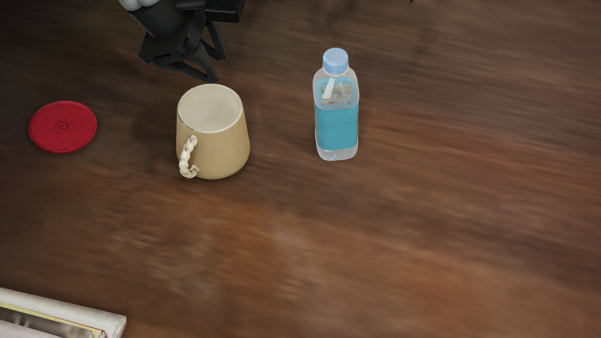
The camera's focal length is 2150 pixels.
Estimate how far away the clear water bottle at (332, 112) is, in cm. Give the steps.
True size ≈ 5.4 cm
Edges: (314, 113), (358, 111)
Apparent size = √((358 − 314)² + (113 − 111)²) = 44 px
Distance from the camera = focal length × true size / apparent size = 2150 × 5.4 / 44 = 263.9 cm
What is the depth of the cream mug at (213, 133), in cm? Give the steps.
True size ≈ 11.9 cm
Edges: (213, 84), (213, 179)
Apparent size = 179 − 84 = 95 px
Distance from the camera = focal length × true size / apparent size = 2150 × 11.9 / 95 = 269.3 cm
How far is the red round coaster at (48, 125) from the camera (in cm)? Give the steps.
True size ≈ 8.8 cm
Edges: (28, 127), (96, 127)
Apparent size = 96 − 28 = 68 px
Distance from the camera = focal length × true size / apparent size = 2150 × 8.8 / 68 = 278.2 cm
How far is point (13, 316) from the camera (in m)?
2.488
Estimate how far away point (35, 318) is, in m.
2.485
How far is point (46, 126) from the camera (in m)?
2.752
